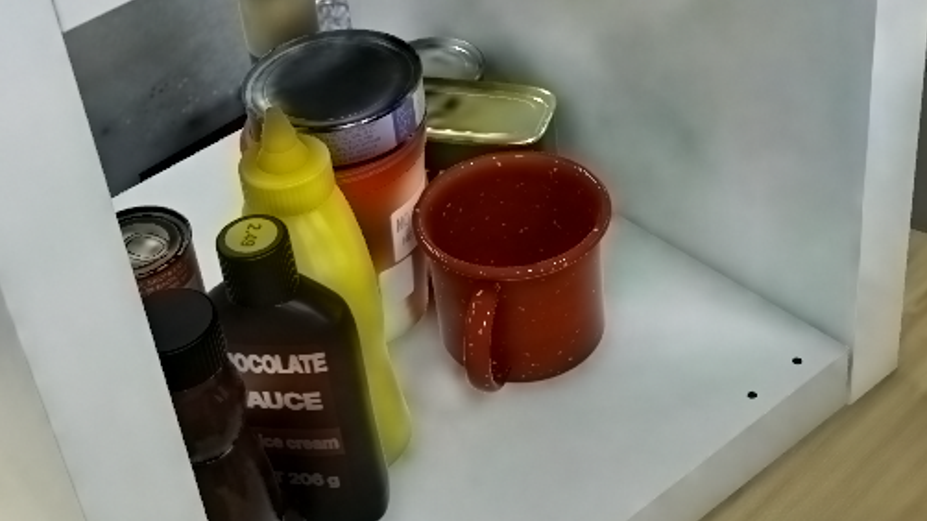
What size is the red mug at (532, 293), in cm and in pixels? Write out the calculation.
Real size ≈ 11.4 cm
Opposite edges: (494, 153), (555, 376)
Size in pixels = √((555 − 494)² + (376 − 153)²) = 231 px
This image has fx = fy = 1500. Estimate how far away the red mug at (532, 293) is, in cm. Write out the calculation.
Depth = focal length × real size / size in pixels = 1500 × 11.4 / 231 = 74.0 cm
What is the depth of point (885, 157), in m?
0.657
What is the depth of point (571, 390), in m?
0.718
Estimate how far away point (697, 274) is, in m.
0.771
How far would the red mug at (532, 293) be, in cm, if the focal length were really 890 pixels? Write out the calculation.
Depth = focal length × real size / size in pixels = 890 × 11.4 / 231 = 43.9 cm
